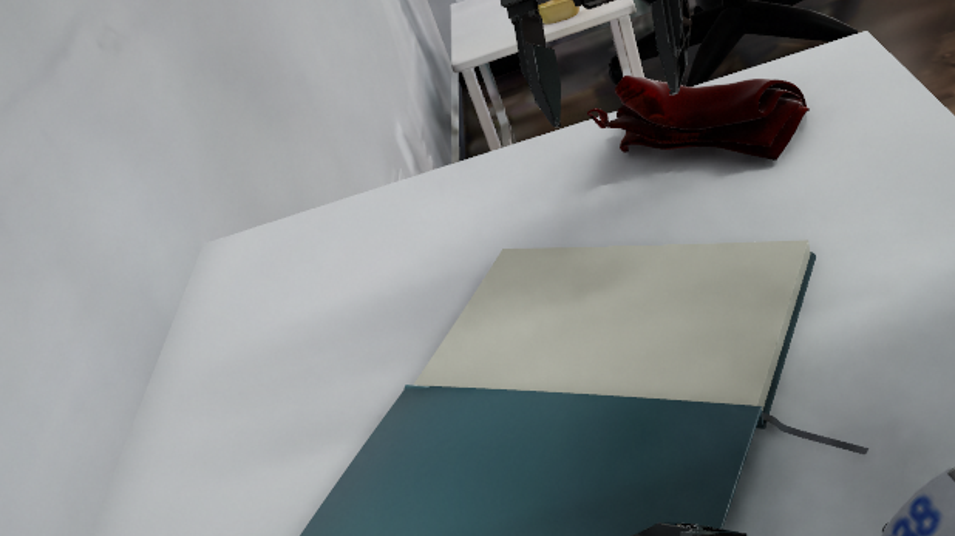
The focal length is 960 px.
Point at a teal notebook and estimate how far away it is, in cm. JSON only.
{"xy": [615, 343], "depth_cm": 55.5}
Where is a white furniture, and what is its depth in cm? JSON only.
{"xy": [493, 31], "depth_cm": 201.2}
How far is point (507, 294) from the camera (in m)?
0.630
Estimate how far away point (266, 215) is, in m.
1.043
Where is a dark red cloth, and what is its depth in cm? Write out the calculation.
Pixel: (781, 105)
Opposite edges: (590, 110), (800, 120)
Apparent size = √((800 − 590)² + (120 − 110)²) = 210 px
Actual size ≈ 14.8 cm
Depth = focal length × actual size ÷ apparent size = 960 × 14.8 ÷ 210 = 67.7 cm
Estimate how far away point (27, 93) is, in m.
0.664
